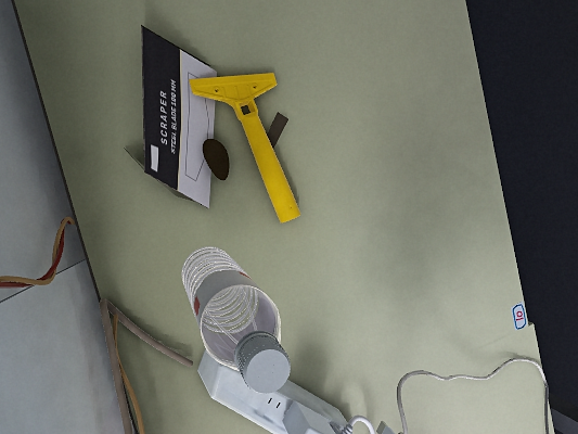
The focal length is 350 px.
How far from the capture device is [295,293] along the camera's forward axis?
1.518ft

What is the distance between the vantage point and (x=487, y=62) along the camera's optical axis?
4.829 feet

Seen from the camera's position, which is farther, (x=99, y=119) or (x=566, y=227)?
(x=566, y=227)

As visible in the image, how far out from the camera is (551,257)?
1595 millimetres

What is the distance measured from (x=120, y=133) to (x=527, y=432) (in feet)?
2.498

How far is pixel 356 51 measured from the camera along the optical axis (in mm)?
482

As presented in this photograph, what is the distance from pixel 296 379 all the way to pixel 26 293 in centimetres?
33.2

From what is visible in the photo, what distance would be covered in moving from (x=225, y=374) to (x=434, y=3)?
0.585 meters

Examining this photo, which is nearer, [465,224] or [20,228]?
[20,228]

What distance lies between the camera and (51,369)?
0.896 ft

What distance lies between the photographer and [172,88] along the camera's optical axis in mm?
387

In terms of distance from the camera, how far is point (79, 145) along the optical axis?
1.260 ft

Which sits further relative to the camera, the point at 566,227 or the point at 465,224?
the point at 566,227

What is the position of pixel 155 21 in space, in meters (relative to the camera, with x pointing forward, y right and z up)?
(0.405, -0.158, 0.231)

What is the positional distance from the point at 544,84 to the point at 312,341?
171.5cm

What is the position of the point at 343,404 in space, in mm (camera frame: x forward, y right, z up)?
(486, 75, -260)

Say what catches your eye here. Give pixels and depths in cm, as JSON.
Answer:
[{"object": "charging cable", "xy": [467, 377], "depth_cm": 49.7}, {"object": "clear water bottle", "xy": [228, 331], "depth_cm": 24.7}, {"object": "brown cable", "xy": [112, 349], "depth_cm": 35.6}, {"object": "blade", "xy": [273, 137], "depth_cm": 44.7}]

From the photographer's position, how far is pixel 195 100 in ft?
1.330
